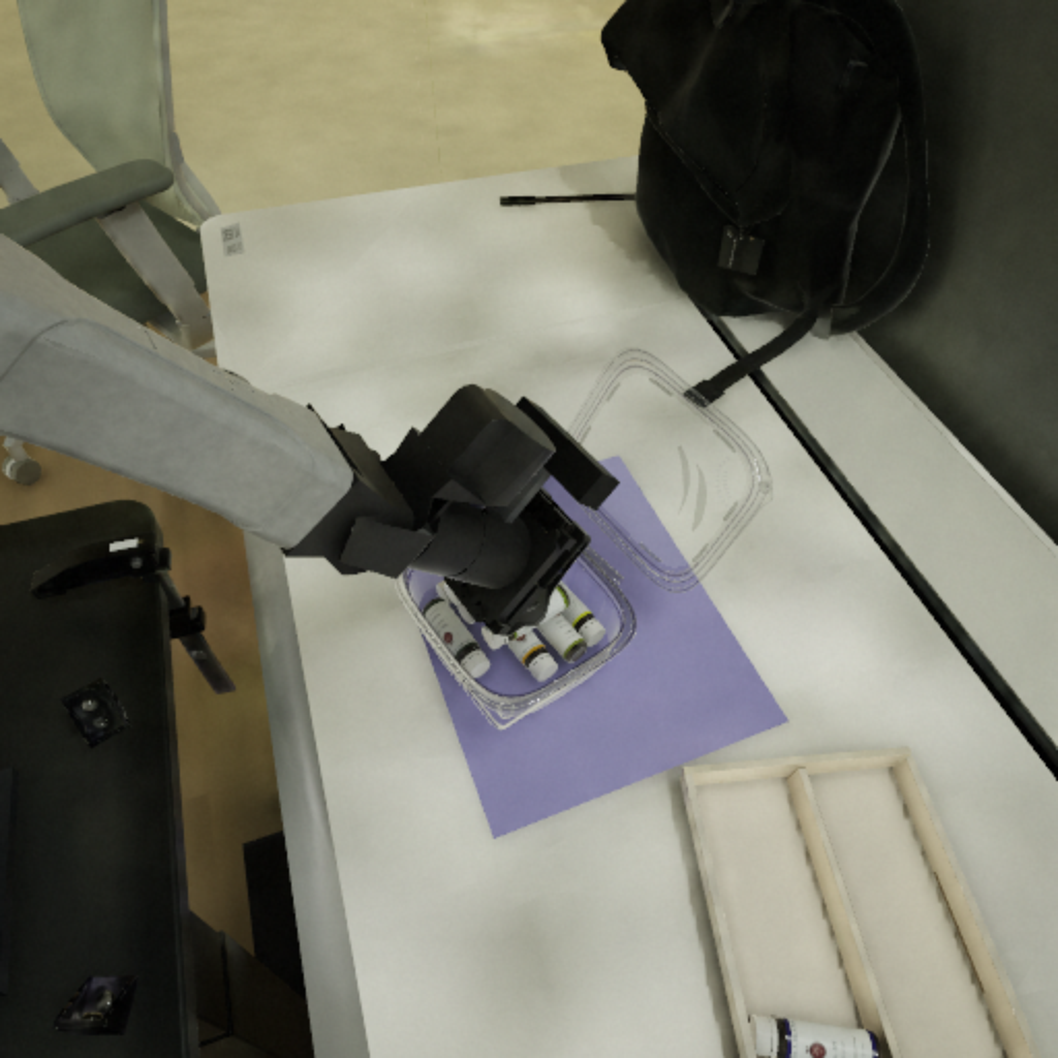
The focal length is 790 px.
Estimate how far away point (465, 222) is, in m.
1.13
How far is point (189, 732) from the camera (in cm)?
139.6
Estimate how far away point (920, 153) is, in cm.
80.2
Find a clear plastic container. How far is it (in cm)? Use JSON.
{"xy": [662, 513], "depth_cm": 65.2}
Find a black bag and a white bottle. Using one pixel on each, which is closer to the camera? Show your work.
Black bag: at (790, 110), depth ≈ 81.5 cm
White bottle: at (573, 643), depth ≈ 66.5 cm
Compare the depths: 66.5 < 81.5
Closer: white bottle
